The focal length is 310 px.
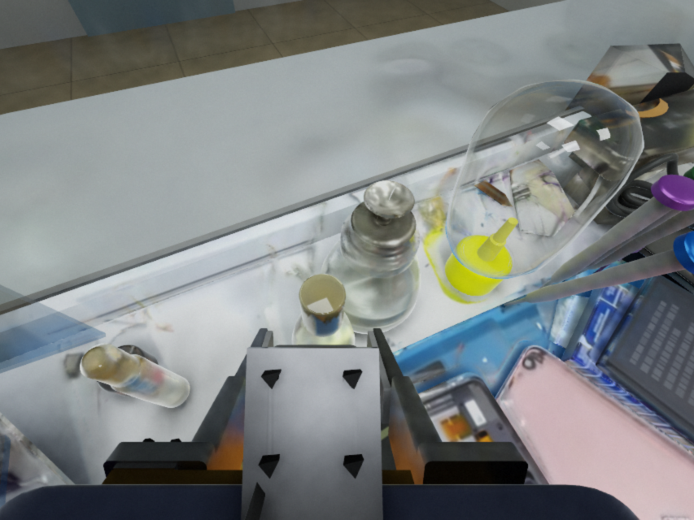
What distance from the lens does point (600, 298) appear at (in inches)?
9.23

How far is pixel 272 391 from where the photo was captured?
0.199 feet

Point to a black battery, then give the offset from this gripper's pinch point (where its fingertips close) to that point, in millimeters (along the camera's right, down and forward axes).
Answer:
[683,354], offset (223, 12, 37)

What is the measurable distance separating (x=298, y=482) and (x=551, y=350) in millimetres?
230

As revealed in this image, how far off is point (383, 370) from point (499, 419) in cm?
9.9

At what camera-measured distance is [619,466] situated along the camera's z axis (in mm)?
190

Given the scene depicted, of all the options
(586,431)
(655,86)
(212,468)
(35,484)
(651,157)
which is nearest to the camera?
(212,468)

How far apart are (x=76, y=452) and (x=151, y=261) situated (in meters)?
0.124

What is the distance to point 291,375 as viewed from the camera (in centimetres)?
6.1

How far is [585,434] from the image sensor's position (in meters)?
0.198

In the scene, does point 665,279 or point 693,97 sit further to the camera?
point 693,97

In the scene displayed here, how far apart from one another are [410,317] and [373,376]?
7.10 inches

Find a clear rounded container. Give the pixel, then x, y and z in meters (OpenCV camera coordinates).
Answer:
(591, 145), at (0.101, -0.048, 0.136)

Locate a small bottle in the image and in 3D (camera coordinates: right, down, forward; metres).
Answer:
[165, 386], at (-0.102, 0.071, 0.164)

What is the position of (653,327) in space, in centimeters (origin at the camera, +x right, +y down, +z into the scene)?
(19.8, 4.4, 21.6)

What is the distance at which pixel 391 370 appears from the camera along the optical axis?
135mm

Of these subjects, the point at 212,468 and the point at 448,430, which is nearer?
the point at 212,468

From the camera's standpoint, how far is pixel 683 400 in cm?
19.3

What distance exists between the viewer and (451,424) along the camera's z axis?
18.4 cm

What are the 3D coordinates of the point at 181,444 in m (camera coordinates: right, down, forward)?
(-0.047, 0.052, 0.083)
